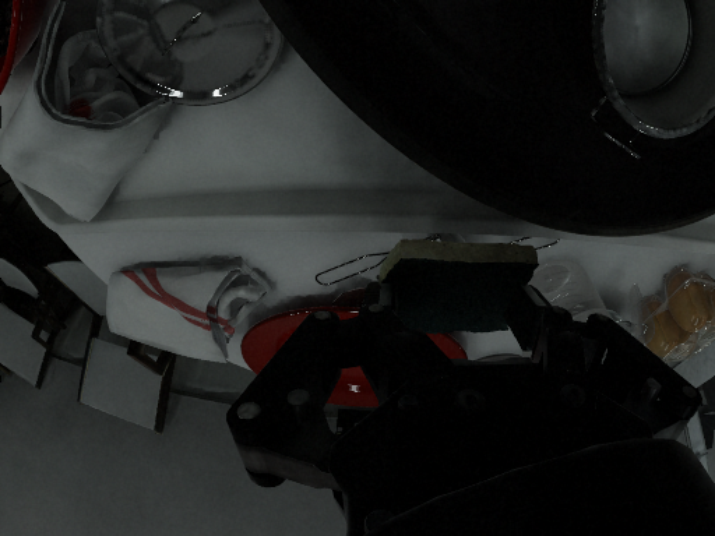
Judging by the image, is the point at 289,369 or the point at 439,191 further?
the point at 439,191

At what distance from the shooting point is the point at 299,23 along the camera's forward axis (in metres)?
0.08

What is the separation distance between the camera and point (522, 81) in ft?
0.43

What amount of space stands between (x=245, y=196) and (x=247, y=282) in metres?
0.10

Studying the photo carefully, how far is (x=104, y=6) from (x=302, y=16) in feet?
0.35

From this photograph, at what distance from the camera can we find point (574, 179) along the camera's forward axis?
0.465 ft

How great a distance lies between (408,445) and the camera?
0.06 meters

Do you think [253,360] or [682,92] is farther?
[253,360]

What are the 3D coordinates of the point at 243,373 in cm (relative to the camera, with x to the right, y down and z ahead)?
(-47.9, 44.4, 130.1)

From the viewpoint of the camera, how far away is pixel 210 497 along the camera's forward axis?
3.076 ft

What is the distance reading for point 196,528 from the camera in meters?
0.85

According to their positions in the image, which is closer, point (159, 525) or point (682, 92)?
point (682, 92)

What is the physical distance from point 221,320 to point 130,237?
0.12 meters

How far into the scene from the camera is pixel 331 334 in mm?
105

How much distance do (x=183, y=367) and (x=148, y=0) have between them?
1501 millimetres

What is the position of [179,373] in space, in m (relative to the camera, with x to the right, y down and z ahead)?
(-0.790, 0.468, 1.285)

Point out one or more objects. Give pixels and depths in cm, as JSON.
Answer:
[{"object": "armchair", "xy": [134, 374], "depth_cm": 111.4}, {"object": "dark green sponge", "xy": [423, 281], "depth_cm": 13.9}, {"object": "white towel", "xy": [198, 303], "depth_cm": 24.3}, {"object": "white cloth", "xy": [80, 143], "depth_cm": 11.9}]

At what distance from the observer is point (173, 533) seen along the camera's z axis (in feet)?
2.69
